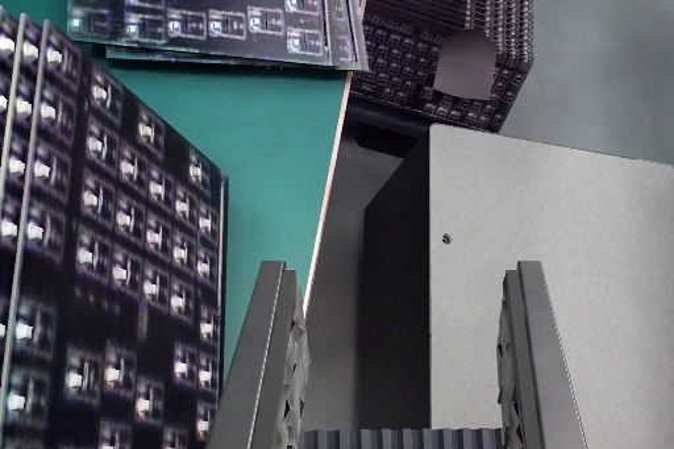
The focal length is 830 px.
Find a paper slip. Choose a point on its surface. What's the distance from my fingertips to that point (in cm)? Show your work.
Where the fingertips would meet: pixel (402, 314), depth ~ 14.9 cm
Paper slip: pixel (469, 67), depth ~ 109.3 cm
Forward = object depth - fingertip depth = 109.3 - 14.9 = 94.4 cm
Right of the fingertips ~ 6.7 cm
Down from the fingertips ~ -23.7 cm
Straight-line distance = sqrt(forward**2 + right**2 + down**2) = sqrt(94.4**2 + 6.7**2 + (-23.7)**2) = 97.6 cm
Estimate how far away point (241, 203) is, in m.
0.388
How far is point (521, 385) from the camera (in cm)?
12.2
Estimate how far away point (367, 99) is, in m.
1.128
